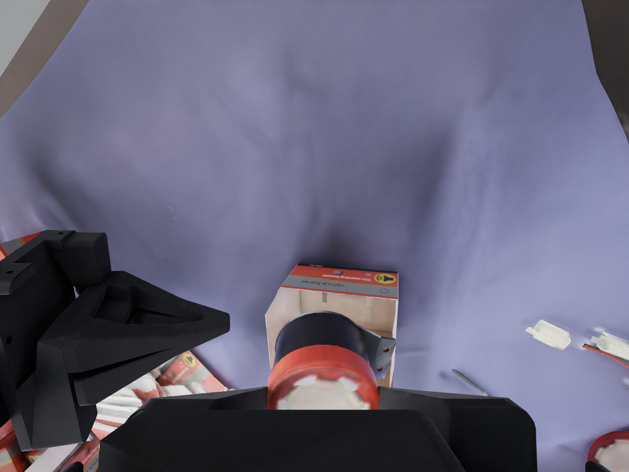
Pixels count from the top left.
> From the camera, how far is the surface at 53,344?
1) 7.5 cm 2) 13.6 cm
2
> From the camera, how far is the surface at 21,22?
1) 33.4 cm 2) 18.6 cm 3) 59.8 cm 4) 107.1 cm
4
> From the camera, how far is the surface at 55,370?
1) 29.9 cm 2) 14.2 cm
2
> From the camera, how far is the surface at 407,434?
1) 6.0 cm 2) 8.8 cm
1
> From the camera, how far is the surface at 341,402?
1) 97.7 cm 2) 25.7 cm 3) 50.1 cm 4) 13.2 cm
4
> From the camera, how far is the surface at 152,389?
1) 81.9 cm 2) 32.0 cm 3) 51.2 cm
2
